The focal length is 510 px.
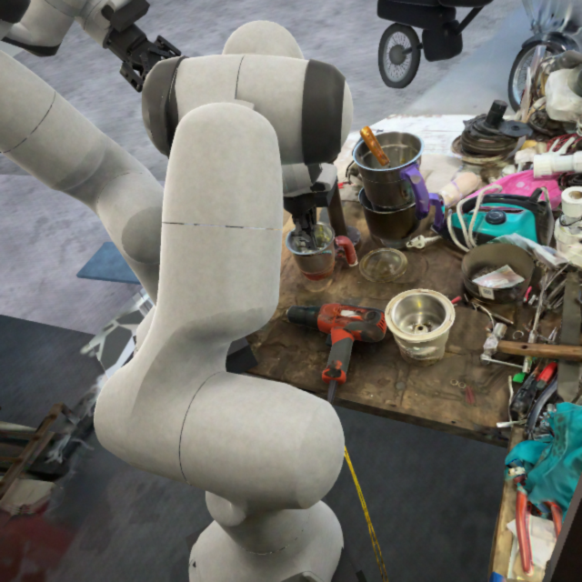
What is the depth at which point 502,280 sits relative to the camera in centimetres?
106.4

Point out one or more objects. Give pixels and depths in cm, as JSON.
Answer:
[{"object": "round metal container", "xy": [471, 262], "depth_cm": 110.7}, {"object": "red handled pliers", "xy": [522, 532], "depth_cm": 71.4}, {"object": "clear lid", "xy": [387, 267], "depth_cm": 115.9}]

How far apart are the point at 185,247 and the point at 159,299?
6.0 centimetres

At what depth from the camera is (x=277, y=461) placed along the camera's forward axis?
0.414 m

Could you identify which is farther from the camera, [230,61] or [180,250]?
[230,61]

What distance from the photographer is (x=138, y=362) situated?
471 mm

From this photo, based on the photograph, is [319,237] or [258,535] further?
[319,237]

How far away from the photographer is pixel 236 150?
0.420 metres

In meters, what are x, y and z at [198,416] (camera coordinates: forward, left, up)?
(0.446, 0.080, -0.109)

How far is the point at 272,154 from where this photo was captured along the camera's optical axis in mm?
443

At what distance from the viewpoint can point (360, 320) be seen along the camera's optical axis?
1.012 metres

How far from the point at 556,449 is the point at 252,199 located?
1.948 ft

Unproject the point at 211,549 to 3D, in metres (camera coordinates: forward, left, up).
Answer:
(0.664, 0.103, -0.335)

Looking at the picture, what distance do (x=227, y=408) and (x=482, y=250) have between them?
0.827 meters

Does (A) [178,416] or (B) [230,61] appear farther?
(B) [230,61]

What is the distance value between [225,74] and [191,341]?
0.257 meters

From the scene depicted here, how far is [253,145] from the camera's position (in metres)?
0.427

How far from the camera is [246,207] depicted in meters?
0.425
